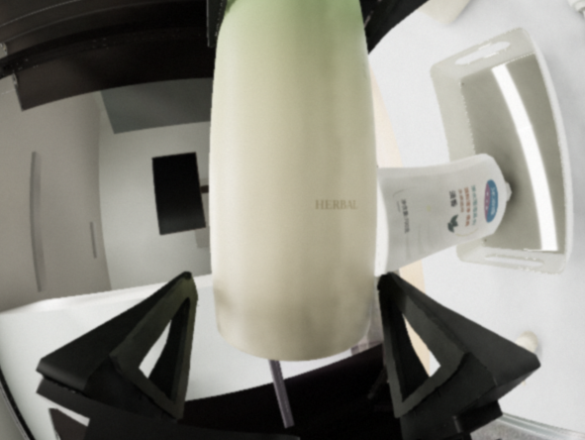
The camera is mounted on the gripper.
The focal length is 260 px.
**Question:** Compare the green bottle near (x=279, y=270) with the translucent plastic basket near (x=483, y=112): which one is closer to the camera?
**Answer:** the green bottle

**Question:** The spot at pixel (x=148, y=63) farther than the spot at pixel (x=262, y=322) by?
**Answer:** 113.2 cm

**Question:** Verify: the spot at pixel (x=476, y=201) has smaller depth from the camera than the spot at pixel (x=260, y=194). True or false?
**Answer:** false

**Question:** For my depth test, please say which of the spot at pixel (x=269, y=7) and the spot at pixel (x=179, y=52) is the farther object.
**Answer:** the spot at pixel (x=179, y=52)

